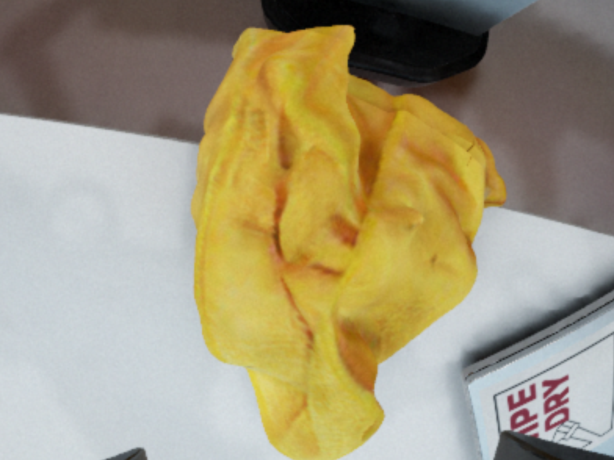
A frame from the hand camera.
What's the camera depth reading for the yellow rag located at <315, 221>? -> 125 millimetres
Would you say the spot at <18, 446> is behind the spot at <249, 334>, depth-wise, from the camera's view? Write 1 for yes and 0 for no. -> 1
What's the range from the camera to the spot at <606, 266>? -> 194 millimetres
